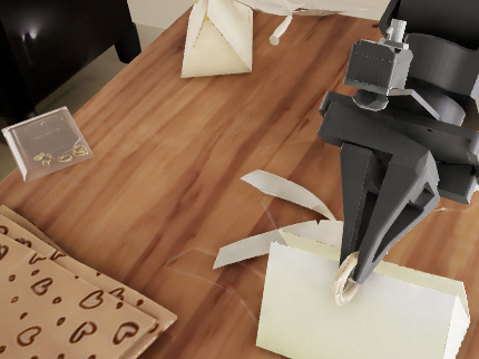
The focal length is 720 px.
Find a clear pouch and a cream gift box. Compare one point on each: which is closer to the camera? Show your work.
Clear pouch: pixel (62, 147), depth ≈ 67.5 cm
Cream gift box: pixel (341, 320), depth ≈ 46.8 cm
Comparison: 46.8 < 67.5
Closer to the camera: cream gift box
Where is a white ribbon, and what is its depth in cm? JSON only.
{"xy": [283, 2], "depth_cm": 80.1}
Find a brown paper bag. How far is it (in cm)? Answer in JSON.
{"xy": [139, 300], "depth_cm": 52.5}
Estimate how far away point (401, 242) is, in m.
0.56
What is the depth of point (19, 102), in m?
2.04
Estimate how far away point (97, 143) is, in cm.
68.8
